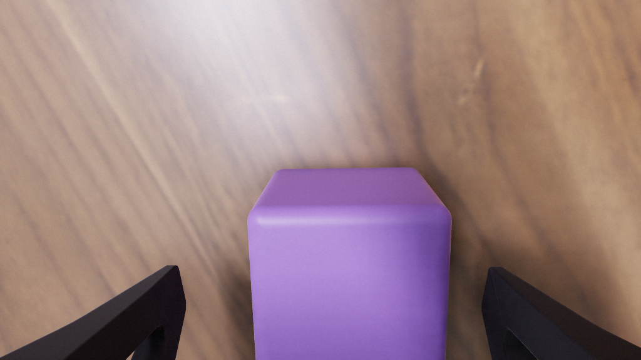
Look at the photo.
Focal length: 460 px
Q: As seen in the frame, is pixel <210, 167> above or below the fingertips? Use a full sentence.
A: Pixel <210, 167> appears above the fingertips in the frame.
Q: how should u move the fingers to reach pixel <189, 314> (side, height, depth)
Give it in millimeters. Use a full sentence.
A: In the end effector's own frame, reaching pixel <189, 314> takes a move of 44 mm to the left, 27 mm down and 16 mm forward.
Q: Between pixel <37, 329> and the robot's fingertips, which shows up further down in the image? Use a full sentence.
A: In the image, pixel <37, 329> appears further down.
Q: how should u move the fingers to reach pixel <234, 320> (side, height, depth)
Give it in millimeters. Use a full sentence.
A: In the end effector's own frame, reaching pixel <234, 320> takes a move of 30 mm to the left, 29 mm down and 15 mm forward.
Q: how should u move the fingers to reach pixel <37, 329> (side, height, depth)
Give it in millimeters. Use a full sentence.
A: In the end effector's own frame, reaching pixel <37, 329> takes a move of 93 mm to the left, 34 mm down and 14 mm forward.
